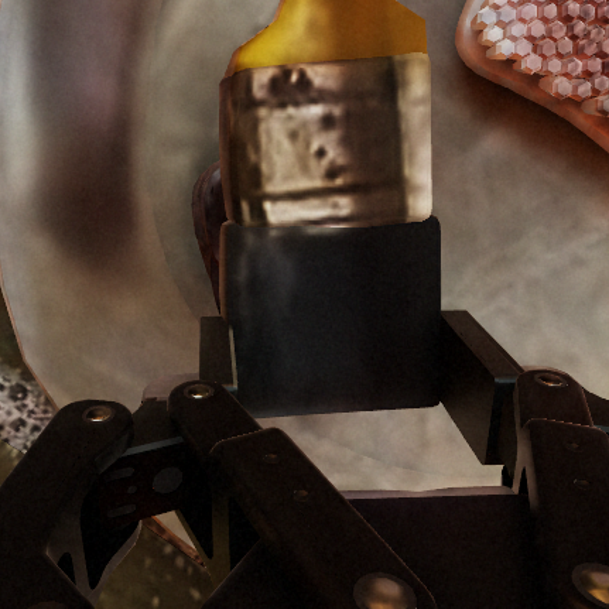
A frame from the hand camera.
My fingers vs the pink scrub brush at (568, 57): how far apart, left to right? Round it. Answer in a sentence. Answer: The horizontal offset in the image from the tool tip to the pink scrub brush at (568, 57) is 12 cm right.
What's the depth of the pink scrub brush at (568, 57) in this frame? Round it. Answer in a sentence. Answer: The depth of the pink scrub brush at (568, 57) is 26 cm.
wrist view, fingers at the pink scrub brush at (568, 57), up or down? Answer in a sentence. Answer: In the wrist camera frame, the gripper points at the pink scrub brush at (568, 57) by going up.
